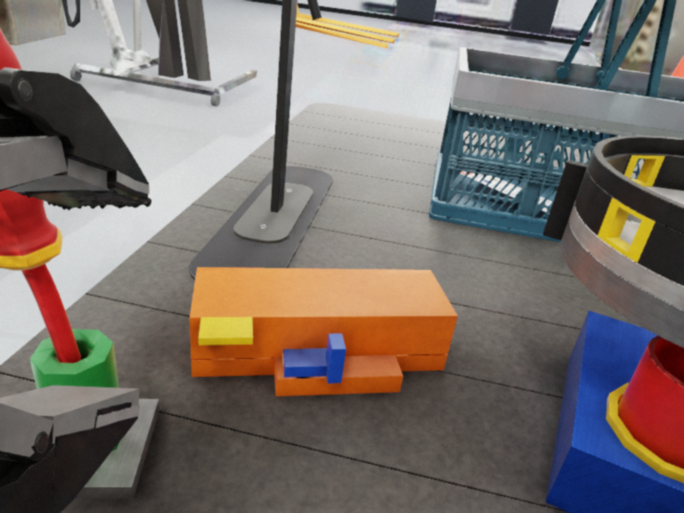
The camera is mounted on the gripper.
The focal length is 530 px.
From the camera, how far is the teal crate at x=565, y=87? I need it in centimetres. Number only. 46.3
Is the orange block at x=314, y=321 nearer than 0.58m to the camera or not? Yes.
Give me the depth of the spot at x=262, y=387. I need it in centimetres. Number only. 30.7
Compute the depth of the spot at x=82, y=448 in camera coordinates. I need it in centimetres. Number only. 12.4
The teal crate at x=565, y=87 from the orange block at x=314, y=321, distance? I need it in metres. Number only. 0.326
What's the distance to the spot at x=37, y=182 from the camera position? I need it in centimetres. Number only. 12.7
